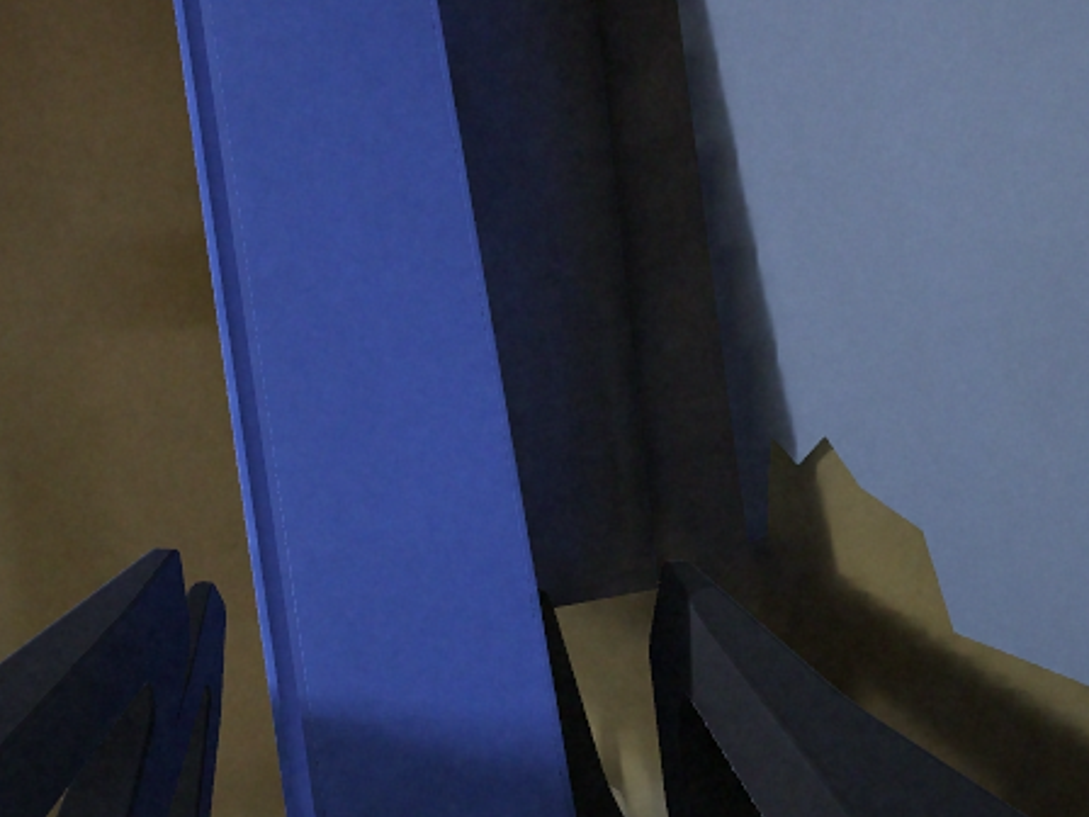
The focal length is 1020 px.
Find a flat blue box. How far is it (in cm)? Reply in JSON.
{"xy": [331, 122], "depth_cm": 9.4}
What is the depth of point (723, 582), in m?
0.154
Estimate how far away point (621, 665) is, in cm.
21.4
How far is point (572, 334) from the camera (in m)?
0.174
